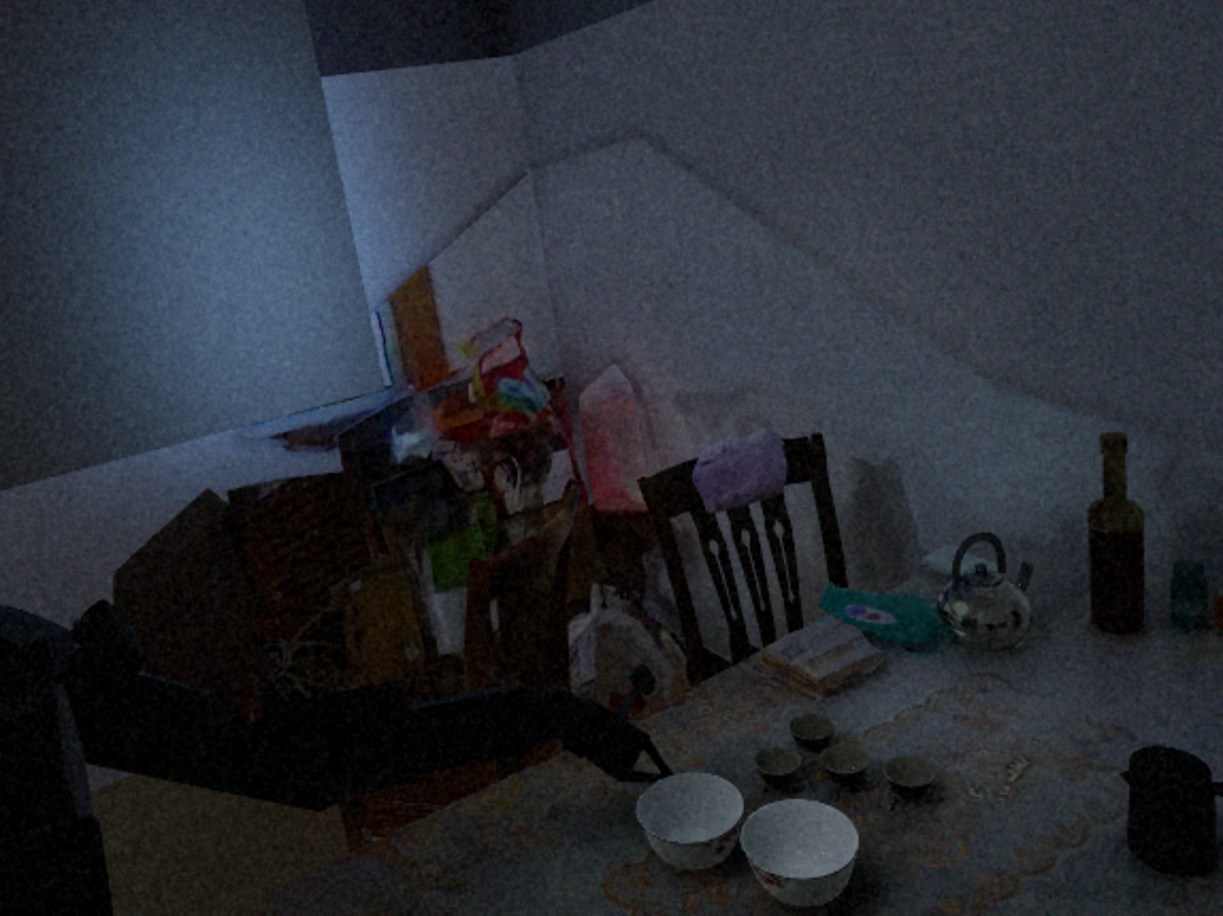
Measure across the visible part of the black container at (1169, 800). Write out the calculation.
Actual span ≈ 13.1 cm
Edge pixels: (1165, 873), (1173, 747)
Span in pixels = √((1173 − 1165)² + (873 − 747)²) = 126 px
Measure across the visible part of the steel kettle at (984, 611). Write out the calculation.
Actual span ≈ 15.7 cm
Edge pixels: (970, 649), (1005, 559)
Span in pixels = √((1005 − 970)² + (649 − 559)²) = 97 px
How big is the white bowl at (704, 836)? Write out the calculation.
Actual span ≈ 12.5 cm
Edge pixels: (639, 821), (740, 821)
Span in pixels = 740 − 639 = 101 px
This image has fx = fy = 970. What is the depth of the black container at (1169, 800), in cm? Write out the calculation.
Depth = focal length × actual span ÷ span in pixels = 970 × 13.1 ÷ 126 = 100.8 cm
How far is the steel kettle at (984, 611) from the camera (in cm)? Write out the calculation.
Depth = focal length × actual span ÷ span in pixels = 970 × 15.7 ÷ 97 = 157.0 cm
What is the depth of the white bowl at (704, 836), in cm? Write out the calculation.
Depth = focal length × actual span ÷ span in pixels = 970 × 12.5 ÷ 101 = 120.0 cm
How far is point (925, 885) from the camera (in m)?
1.09
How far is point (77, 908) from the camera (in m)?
0.55
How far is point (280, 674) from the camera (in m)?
2.30
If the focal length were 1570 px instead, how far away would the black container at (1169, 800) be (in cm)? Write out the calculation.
Depth = focal length × actual span ÷ span in pixels = 1570 × 13.1 ÷ 126 = 163.2 cm
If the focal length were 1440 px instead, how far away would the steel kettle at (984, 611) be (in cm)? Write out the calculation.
Depth = focal length × actual span ÷ span in pixels = 1440 × 15.7 ÷ 97 = 233.1 cm
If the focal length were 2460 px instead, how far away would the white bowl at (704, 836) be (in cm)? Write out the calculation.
Depth = focal length × actual span ÷ span in pixels = 2460 × 12.5 ÷ 101 = 304.5 cm
